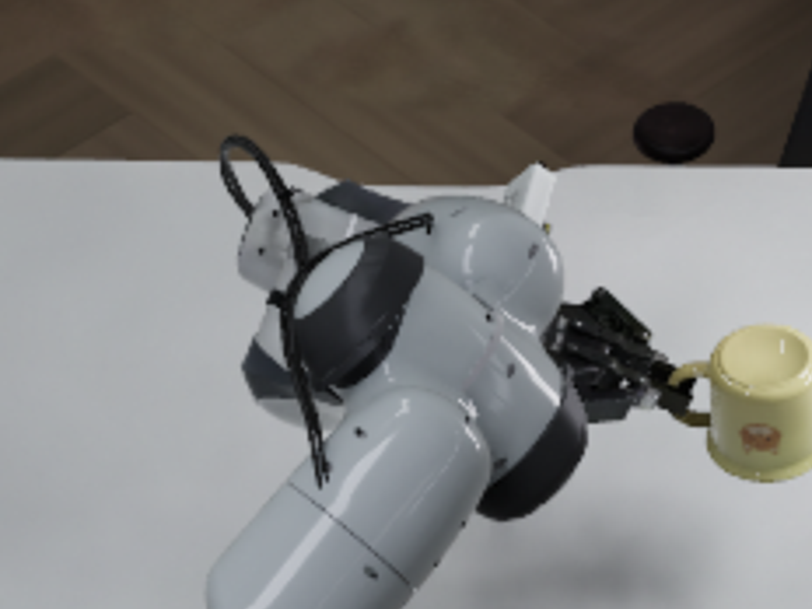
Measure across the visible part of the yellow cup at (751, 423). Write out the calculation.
Real size ≈ 11.7 cm
Edge pixels: (739, 329), (759, 482)
Apparent size = √((759 − 739)² + (482 − 329)²) = 154 px
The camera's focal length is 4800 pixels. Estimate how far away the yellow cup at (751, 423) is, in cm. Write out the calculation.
Distance = focal length × real size ÷ apparent size = 4800 × 11.7 ÷ 154 = 364.7 cm
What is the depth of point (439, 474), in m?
3.038
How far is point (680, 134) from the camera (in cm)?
477.6
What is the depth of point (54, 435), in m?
3.859
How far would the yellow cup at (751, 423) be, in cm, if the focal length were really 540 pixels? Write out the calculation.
Distance = focal length × real size ÷ apparent size = 540 × 11.7 ÷ 154 = 41.0 cm
